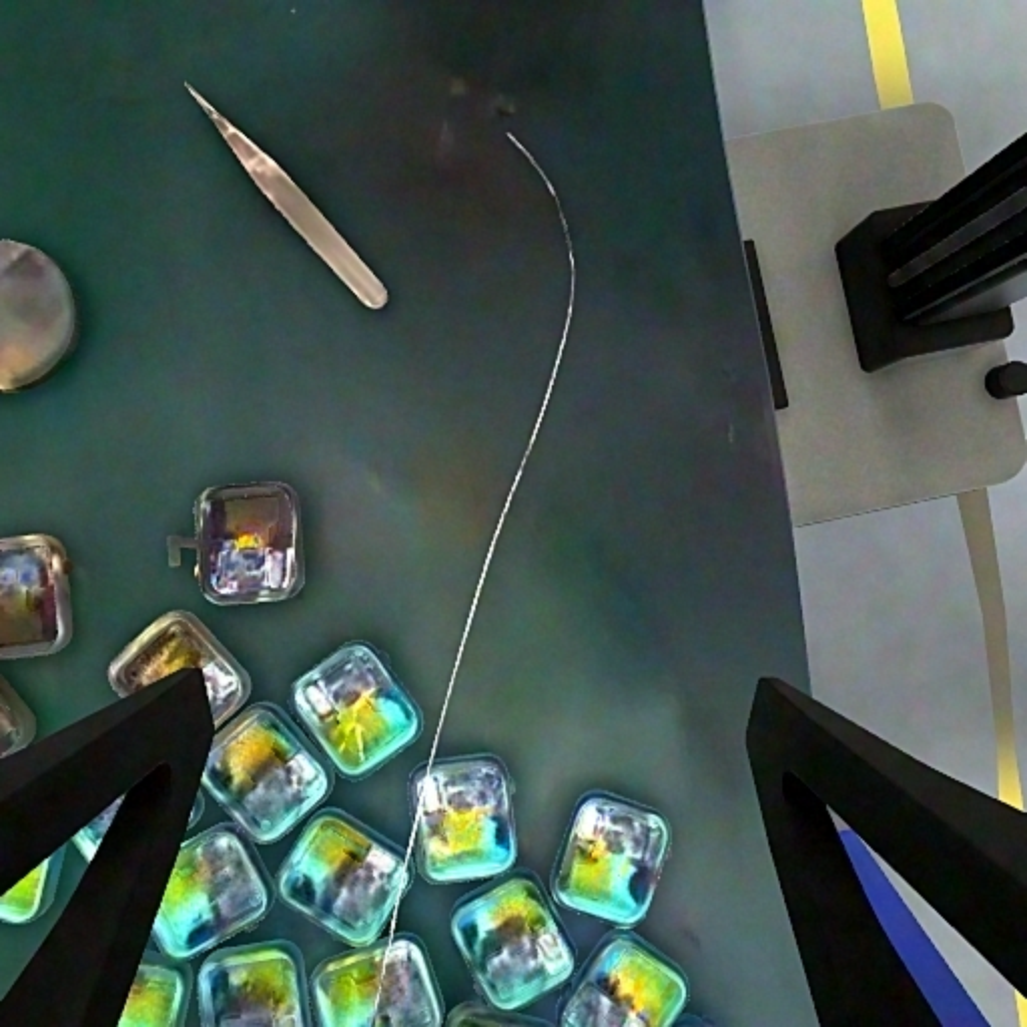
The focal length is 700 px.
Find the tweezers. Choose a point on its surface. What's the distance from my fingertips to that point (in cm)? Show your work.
Where the fingertips would meet: at (482, 702), depth ≈ 11.5 cm
Tweezers: at (265, 169), depth ≈ 26.3 cm
Forward = object depth − fingertip depth = 26.3 − 11.5 = 14.8 cm
Right of the fingertips ≈ -8.8 cm
Down from the fingertips ≈ -16.0 cm
Straight-line distance = √(forward² + right² + down²) = √(14.8² + (-8.8)² + (-16.0)²) = 23.5 cm
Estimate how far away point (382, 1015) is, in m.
0.257
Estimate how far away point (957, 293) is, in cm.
65.2
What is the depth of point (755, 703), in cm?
11.4
